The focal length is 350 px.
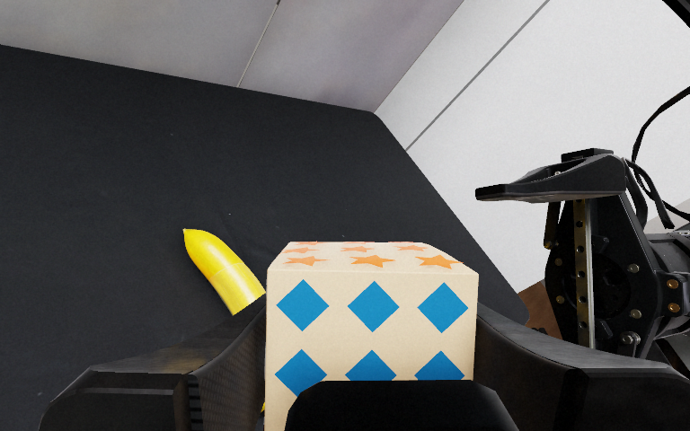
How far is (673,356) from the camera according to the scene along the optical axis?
1.187 feet

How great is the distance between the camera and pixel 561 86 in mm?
643

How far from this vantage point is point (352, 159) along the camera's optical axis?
0.672 metres

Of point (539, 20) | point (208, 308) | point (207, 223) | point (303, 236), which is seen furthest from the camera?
point (539, 20)

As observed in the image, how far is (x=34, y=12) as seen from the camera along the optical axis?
371mm

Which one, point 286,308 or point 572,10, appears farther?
point 572,10

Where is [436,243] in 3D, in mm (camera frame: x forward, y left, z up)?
(659, -173, -54)

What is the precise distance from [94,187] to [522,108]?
713mm

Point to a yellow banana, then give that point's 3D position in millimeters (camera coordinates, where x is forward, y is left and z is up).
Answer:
(203, 250), at (330, 134, -34)

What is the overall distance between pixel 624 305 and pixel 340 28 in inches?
23.10

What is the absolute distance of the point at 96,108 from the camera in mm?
394

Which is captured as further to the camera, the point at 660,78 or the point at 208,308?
the point at 660,78

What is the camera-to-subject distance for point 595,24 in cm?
60.0

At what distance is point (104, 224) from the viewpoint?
1.048 ft

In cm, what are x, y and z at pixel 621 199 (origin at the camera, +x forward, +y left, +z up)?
(19.9, -15.8, 0.9)

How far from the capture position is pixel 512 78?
69.3 cm

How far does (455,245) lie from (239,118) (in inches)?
18.37

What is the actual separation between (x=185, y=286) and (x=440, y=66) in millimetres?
706
